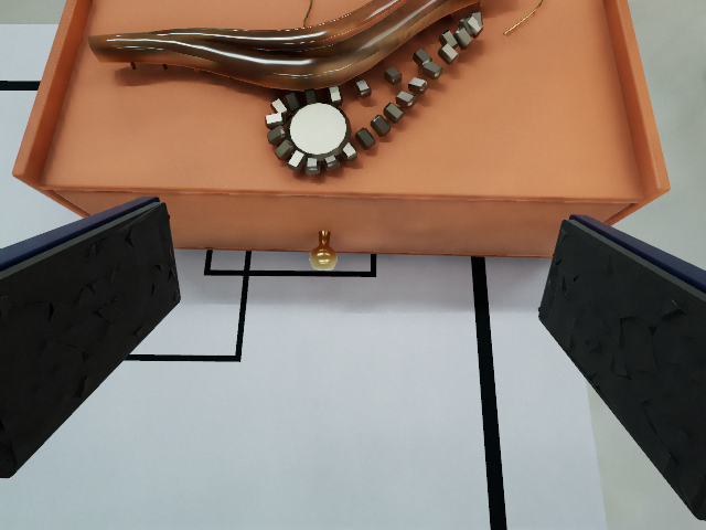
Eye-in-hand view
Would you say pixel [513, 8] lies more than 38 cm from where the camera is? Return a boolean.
false
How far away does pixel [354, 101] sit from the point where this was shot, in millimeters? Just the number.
162
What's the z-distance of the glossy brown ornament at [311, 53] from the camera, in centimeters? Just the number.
15.1
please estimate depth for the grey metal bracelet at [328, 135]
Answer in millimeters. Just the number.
148
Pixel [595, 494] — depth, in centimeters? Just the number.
18.7
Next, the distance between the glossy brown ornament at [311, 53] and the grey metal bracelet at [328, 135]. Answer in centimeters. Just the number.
3.4
